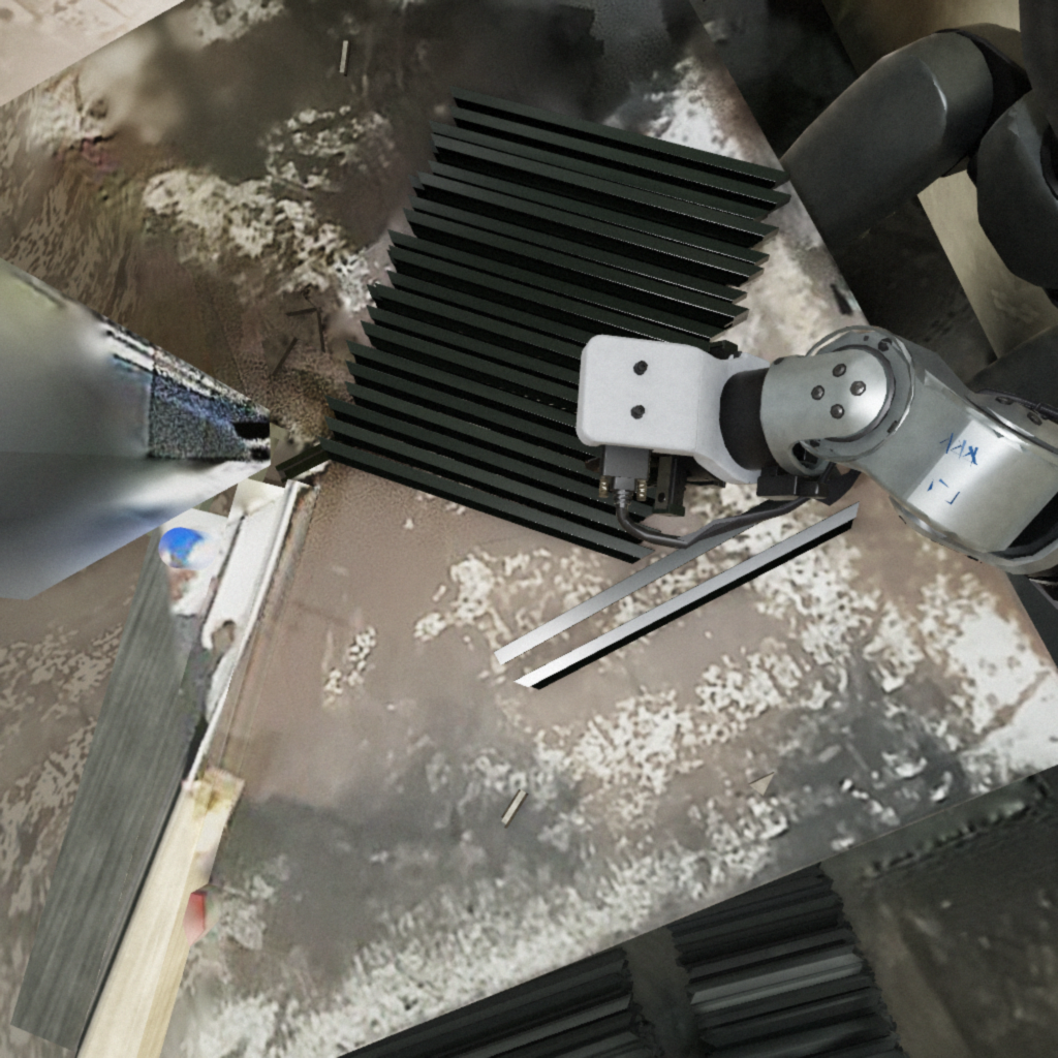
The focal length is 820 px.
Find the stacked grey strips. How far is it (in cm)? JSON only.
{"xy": [702, 933], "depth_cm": 117.5}
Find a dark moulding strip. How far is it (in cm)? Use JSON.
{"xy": [405, 349], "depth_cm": 55.0}
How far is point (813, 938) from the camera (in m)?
1.140
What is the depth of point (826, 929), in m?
1.136
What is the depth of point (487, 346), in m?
0.546
